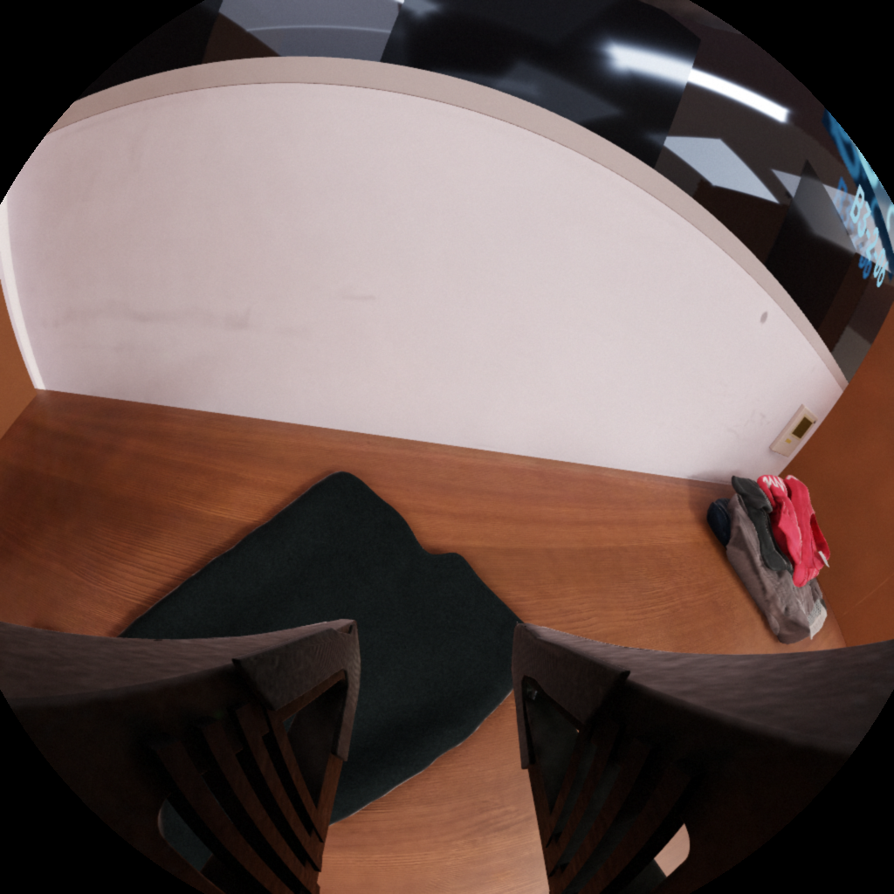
What side-to-side motion aligns the claw with the point at 245,361?
Answer: 8.5 in to the left
Horizontal alignment with the point at 284,452 requires moving which way, left or right?
Answer: left
Across and up/down, how far is the point at 607,268 from where the TCP is pointing?
Answer: 6.5 in to the right; 8.8 in up
Robot, how far forward along the gripper's pointing direction is the point at 245,361 from your fingertips?
Answer: about 10.3 in
Advance the TCP 27 in along its approach direction: would it remain short of the point at 284,452?
Answer: no
How should the TCP move vertically in its camera image, up or down, to point straight at the point at 284,452?
Answer: up
How far should the end effector advance along its axis to be level with the point at 607,268?
Answer: about 9.1 in
